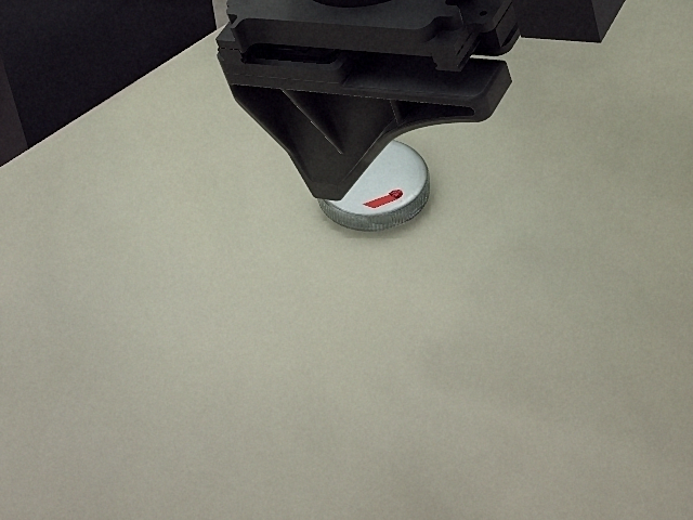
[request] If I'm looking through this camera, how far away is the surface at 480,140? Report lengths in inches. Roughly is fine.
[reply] 31
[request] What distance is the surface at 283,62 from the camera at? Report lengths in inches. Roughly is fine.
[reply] 22
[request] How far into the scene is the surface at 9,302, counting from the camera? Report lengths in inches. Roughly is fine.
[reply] 29
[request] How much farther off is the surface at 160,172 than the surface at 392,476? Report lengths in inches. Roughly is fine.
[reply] 5
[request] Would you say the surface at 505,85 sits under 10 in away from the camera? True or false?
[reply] False.
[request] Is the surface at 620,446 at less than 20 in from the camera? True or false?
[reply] False.
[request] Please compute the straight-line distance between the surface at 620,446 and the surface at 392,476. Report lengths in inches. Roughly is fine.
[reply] 4
